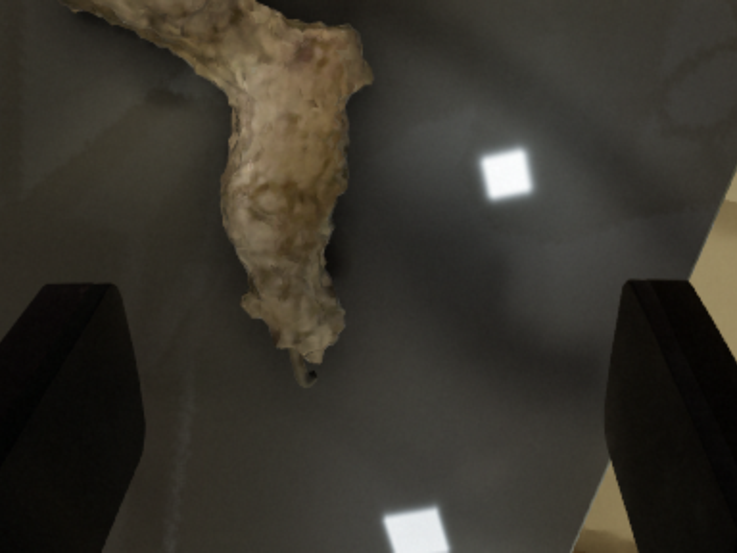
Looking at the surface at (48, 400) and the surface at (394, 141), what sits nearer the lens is the surface at (48, 400).
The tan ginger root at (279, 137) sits 135 mm from the camera.
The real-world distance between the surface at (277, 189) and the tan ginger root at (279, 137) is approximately 9 mm.
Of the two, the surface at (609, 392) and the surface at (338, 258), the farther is the surface at (338, 258).
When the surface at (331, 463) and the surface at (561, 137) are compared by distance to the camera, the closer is the surface at (561, 137).
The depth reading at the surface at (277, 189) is 137 mm.
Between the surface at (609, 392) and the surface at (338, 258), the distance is 75 mm.
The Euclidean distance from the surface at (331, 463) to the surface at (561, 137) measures 85 mm.
